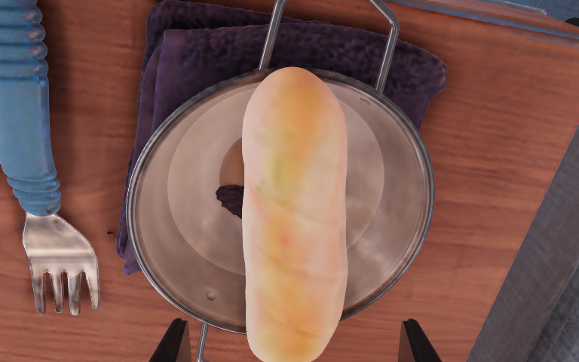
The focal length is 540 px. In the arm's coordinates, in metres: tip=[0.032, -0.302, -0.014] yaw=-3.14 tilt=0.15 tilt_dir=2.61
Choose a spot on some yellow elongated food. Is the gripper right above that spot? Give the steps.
Yellow elongated food: at (314, 260)
Going straight down, the gripper lands at: (273, 224)
Error right in the image ≈ 0.011 m
Error up in the image ≈ -0.011 m
Image right, in the arm's axes = (cos(yaw), sin(yaw)) = (cos(-3.14), sin(-3.14)) = (-1.000, -0.002)
Image up, in the arm's axes = (-sin(yaw), cos(yaw)) = (0.002, -1.000)
Move = error right × image right + error up × image up = 0.011 × (-1.000, -0.002) + (-0.011) × (0.002, -1.000) = (-0.011, 0.011) m
Goal = tip + move = (0.032, -0.302) + (-0.011, 0.011) = (0.021, -0.291) m
Length of the move = √((-0.011)² + 0.011²) = 0.016 m
Lined up (within 0.02 m)? 0.016 < 0.02, so yes
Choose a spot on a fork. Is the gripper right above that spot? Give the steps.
Fork: at (30, 167)
Going straight down, the gripper lands at: (273, 224)
Error right in the image ≈ -0.078 m
Error up in the image ≈ 0.001 m
Image right, in the arm's axes = (cos(yaw), sin(yaw)) = (cos(-3.14), sin(-3.14)) = (-1.000, -0.002)
Image up, in the arm's axes = (-sin(yaw), cos(yaw)) = (0.002, -1.000)
Move = error right × image right + error up × image up = -0.078 × (-1.000, -0.002) + 0.001 × (0.002, -1.000) = (0.078, -0.001) m
Goal = tip + move = (0.032, -0.302) + (0.078, -0.001) = (0.110, -0.303) m
Length of the move = √(0.078² + (-0.001)²) = 0.078 m
Lined up (within 0.02 m)? 0.078 ≥ 0.02, so no
